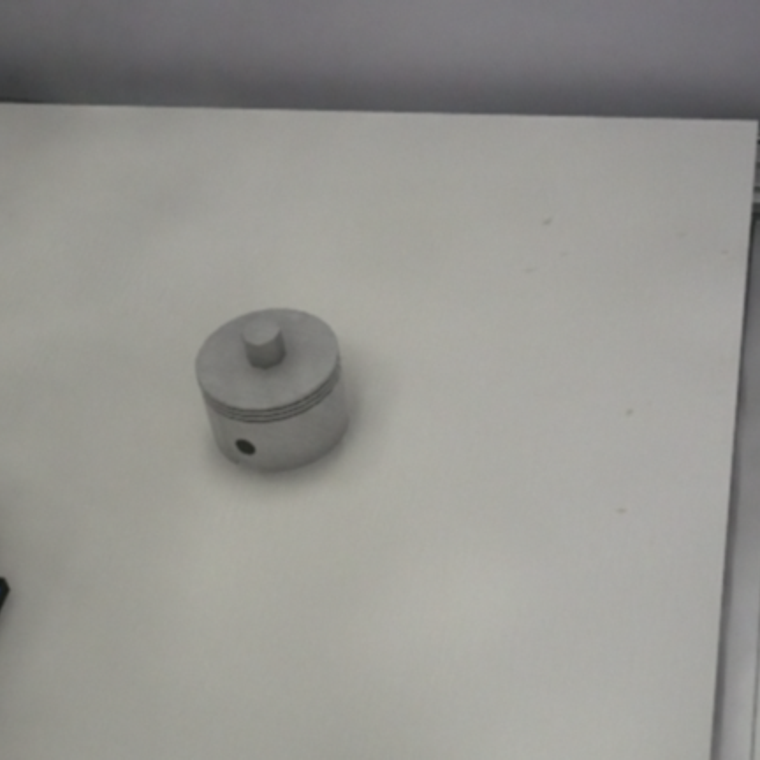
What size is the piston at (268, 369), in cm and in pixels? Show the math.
True size ≈ 10.0 cm
Edges: (257, 311), (289, 469)
Size in pixels = √((289 − 257)² + (469 − 311)²) = 161 px
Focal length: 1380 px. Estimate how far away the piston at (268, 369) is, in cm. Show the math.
Distance from the camera = focal length × true size ÷ size in pixels = 1380 × 10.0 ÷ 161 = 85.7 cm
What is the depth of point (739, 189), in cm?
95.8
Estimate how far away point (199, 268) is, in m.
0.975
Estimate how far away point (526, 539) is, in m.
0.760
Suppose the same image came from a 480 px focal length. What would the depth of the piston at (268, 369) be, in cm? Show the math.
Distance from the camera = focal length × true size ÷ size in pixels = 480 × 10.0 ÷ 161 = 29.8 cm
